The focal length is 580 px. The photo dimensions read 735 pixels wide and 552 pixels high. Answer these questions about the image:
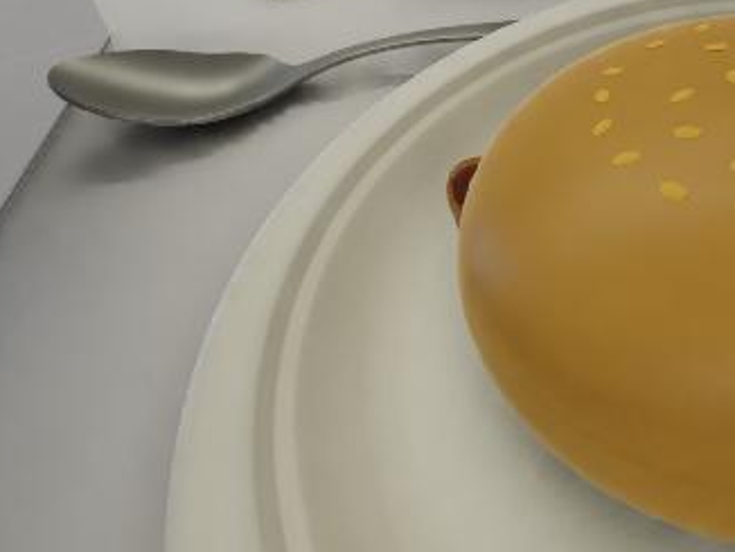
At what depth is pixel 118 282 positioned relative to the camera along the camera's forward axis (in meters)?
0.14

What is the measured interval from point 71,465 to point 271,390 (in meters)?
0.04

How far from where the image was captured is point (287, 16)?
0.21 m

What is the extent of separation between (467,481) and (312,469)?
18 mm

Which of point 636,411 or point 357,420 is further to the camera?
point 357,420

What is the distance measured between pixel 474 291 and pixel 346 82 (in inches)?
4.50

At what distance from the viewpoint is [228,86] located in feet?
0.58

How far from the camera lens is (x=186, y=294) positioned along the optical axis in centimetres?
12.4

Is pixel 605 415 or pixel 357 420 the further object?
pixel 357 420

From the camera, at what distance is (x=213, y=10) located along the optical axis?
247 mm

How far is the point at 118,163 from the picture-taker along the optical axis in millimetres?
174

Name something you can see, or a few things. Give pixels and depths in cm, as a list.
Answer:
- silver spoon (147, 77): 17.9 cm

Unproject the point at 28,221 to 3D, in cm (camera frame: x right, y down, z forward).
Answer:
(-7.8, -1.7, 16.7)

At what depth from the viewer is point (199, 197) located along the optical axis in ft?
0.48

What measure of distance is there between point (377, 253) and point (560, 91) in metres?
0.04

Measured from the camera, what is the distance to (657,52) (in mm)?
64

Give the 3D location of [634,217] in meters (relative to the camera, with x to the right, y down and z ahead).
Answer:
(0.026, -0.005, 0.051)
